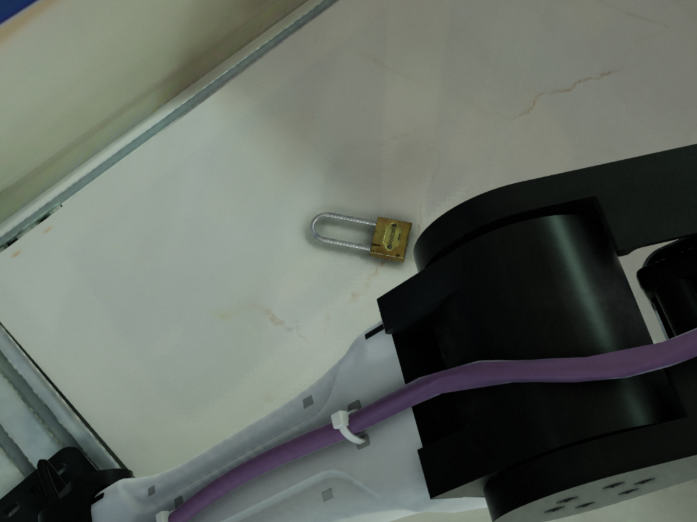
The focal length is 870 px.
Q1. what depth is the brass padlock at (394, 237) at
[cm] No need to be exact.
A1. About 63 centimetres

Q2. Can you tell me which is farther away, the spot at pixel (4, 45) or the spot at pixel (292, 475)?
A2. The spot at pixel (4, 45)

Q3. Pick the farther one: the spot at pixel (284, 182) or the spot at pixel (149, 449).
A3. The spot at pixel (284, 182)

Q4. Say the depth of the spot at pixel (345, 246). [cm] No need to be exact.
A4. About 64 centimetres

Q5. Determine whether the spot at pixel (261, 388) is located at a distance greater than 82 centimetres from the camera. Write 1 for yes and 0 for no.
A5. 0

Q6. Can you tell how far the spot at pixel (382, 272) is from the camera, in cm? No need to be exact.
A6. About 64 centimetres

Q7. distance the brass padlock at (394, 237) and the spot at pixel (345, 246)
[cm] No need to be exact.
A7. About 4 centimetres

